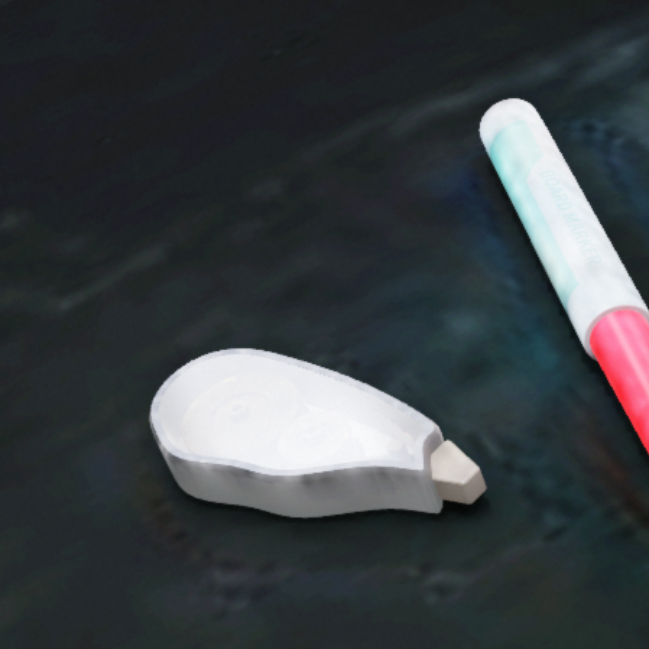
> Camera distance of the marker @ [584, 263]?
0.450 m
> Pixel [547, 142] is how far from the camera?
0.498 m
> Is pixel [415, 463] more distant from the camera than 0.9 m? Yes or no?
no
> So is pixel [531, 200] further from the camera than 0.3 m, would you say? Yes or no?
yes
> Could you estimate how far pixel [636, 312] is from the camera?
0.436 m
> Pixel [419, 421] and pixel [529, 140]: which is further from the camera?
pixel [529, 140]
